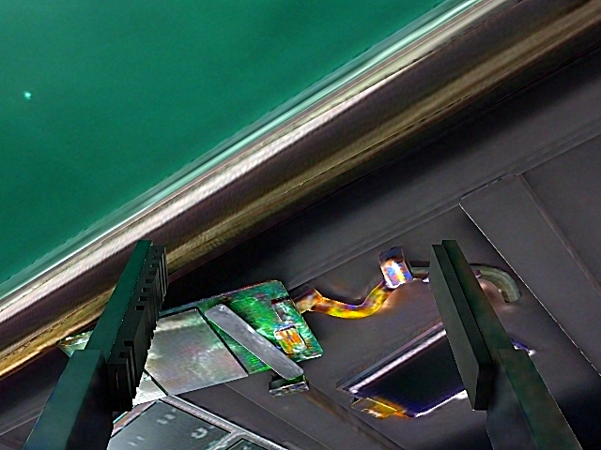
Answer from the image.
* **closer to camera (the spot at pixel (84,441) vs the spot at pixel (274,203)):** the spot at pixel (84,441)
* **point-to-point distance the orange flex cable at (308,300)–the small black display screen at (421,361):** 7.1 centimetres
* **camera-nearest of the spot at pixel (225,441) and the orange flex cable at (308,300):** the orange flex cable at (308,300)
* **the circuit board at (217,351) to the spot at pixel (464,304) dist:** 14.3 centimetres
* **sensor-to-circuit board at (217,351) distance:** 28.9 centimetres
